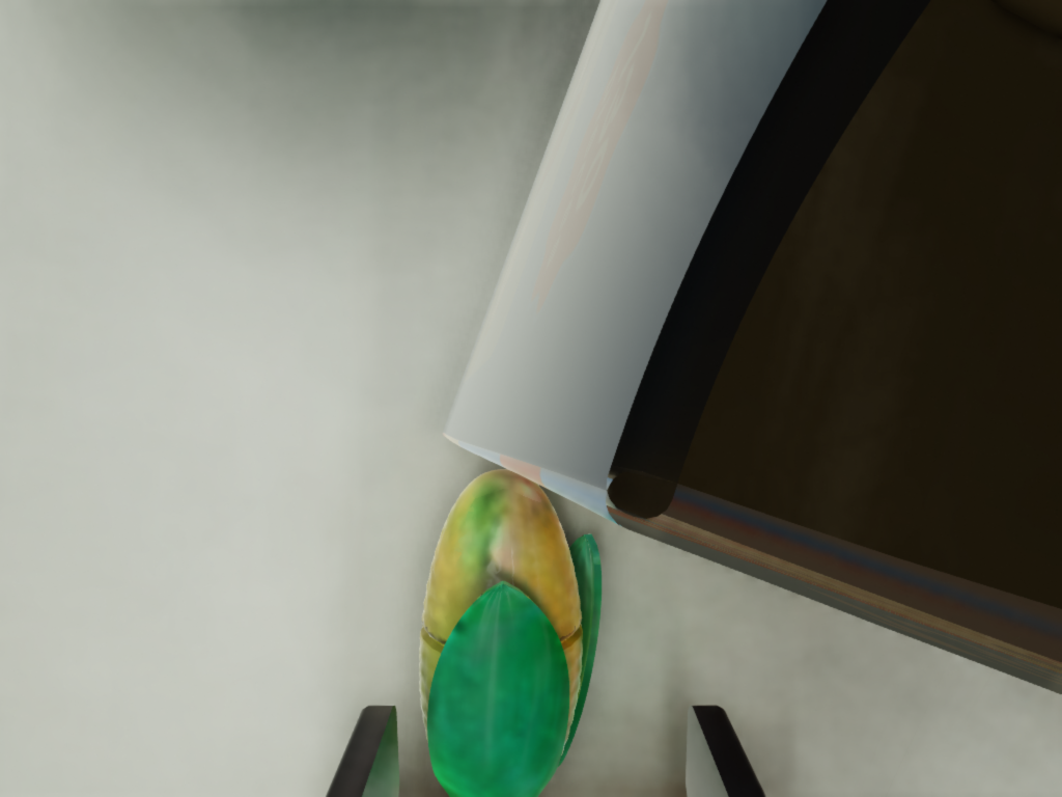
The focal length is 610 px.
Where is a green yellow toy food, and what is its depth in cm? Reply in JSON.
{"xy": [518, 644], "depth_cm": 12.6}
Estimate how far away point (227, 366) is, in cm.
15.8
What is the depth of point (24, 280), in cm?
15.0
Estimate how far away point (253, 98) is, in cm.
16.2
